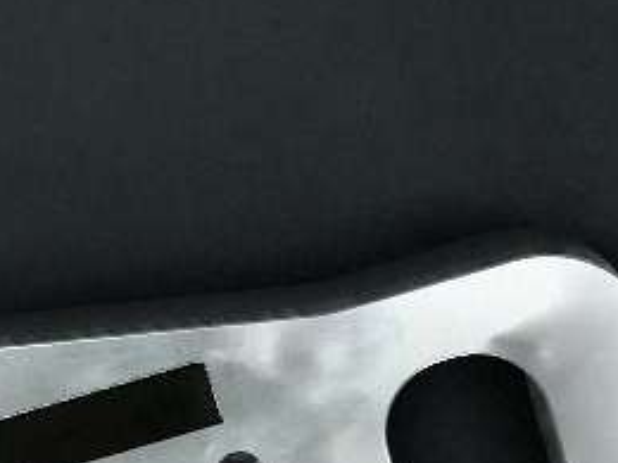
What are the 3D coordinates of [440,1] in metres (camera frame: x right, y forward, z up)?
(0.023, 0.284, 0.040)

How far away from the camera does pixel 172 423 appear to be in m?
0.275

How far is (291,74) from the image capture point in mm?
285

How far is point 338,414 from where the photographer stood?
277 millimetres

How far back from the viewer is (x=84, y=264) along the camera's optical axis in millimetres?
290

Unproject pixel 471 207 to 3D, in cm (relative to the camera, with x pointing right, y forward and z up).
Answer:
(2.9, 29.3, 0.4)

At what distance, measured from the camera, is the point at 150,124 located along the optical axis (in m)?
0.285

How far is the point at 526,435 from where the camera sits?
30.3 centimetres

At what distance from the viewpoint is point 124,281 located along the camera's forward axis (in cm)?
29.1

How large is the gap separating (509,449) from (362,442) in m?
0.037

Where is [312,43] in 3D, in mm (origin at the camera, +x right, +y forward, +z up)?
(1, 284, 33)

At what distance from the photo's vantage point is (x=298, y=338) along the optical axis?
10.79 inches

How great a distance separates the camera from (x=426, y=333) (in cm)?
27.5
